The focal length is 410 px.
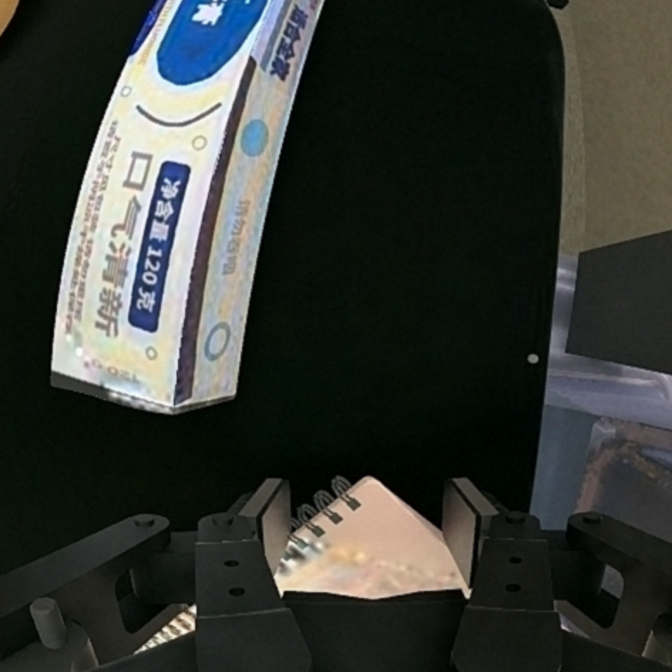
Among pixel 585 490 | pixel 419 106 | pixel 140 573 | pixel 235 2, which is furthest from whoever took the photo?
pixel 585 490

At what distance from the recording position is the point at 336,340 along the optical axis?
0.536 feet

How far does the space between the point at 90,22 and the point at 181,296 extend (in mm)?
204

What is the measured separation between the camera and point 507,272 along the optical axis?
0.520ft

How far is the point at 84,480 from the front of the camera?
173 mm

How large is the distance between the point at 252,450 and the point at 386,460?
58 millimetres

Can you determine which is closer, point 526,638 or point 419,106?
point 526,638

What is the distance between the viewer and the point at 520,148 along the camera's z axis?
0.155 m

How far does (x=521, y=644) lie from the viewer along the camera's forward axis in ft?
0.101

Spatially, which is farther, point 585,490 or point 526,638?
point 585,490

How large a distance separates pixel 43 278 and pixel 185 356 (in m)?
0.112

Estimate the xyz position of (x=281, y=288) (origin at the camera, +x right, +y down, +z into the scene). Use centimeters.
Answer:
(-2.2, -1.9, 16.3)

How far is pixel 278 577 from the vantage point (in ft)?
0.407

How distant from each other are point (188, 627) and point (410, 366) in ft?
0.478

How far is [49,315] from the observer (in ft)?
0.555

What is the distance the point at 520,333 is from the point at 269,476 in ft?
0.407

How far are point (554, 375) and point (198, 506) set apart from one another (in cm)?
49.0

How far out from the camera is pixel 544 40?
0.494 ft

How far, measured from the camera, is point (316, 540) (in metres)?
0.122

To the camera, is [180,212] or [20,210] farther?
[20,210]

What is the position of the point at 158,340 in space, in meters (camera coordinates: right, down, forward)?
(-0.059, 0.001, 0.126)

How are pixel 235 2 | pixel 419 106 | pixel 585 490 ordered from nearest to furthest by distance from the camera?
pixel 235 2 → pixel 419 106 → pixel 585 490

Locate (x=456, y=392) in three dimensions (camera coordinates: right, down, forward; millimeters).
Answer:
(50, 23, 162)
